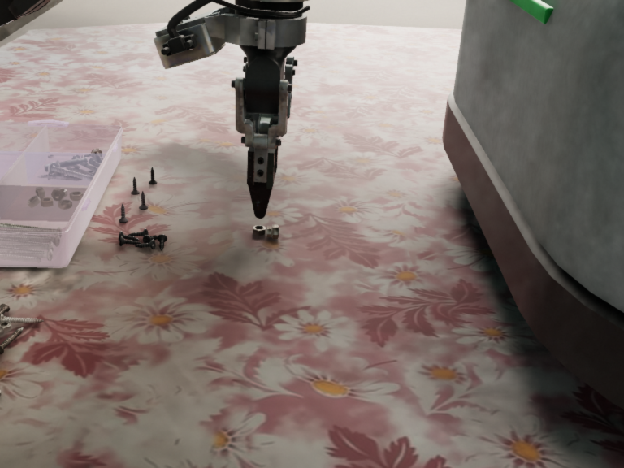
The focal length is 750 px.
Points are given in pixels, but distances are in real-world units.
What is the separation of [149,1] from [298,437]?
143.9 centimetres

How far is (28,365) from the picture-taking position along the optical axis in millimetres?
451

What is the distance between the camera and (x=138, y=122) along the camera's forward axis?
0.881 meters

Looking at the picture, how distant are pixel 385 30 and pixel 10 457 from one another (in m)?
1.236

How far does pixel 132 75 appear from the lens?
1.074 meters

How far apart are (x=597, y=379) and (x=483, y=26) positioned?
0.315 meters

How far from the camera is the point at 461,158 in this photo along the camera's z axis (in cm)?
63.2

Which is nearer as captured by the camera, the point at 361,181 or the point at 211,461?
the point at 211,461

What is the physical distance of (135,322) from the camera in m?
0.499

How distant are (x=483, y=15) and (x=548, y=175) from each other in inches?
8.70

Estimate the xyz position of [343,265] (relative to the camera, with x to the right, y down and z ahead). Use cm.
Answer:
(2.4, 2.4, 58.6)

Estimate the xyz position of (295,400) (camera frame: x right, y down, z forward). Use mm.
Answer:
(-10, 96, 435)

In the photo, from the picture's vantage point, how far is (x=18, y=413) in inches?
16.18

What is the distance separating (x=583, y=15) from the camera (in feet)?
1.289

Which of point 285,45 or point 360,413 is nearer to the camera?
point 360,413

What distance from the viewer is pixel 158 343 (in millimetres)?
479

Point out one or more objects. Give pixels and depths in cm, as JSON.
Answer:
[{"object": "plastic organizer box", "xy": [50, 180], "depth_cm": 69.2}]

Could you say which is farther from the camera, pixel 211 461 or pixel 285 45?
pixel 285 45
